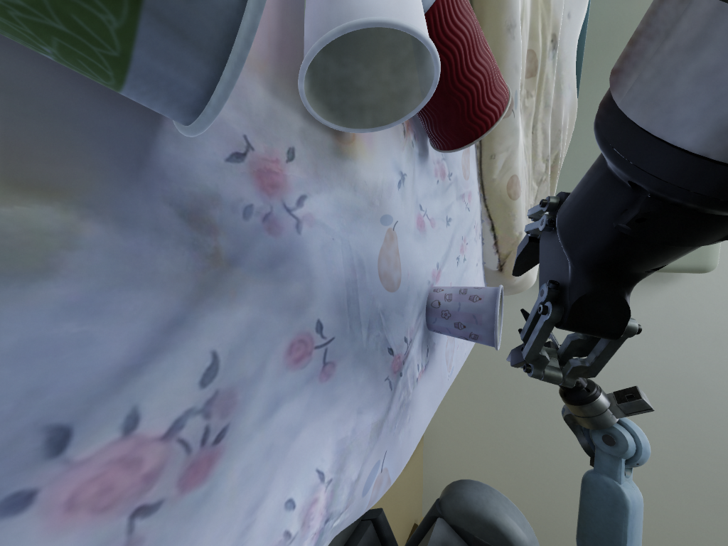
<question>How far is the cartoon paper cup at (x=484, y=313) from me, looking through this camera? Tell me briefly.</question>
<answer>The cartoon paper cup at (x=484, y=313) sits about 236mm away.</answer>
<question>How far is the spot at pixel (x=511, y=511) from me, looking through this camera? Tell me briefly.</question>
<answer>The spot at pixel (x=511, y=511) sits about 344mm away.</answer>
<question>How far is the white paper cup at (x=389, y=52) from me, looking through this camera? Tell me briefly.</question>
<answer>The white paper cup at (x=389, y=52) sits about 151mm away.</answer>
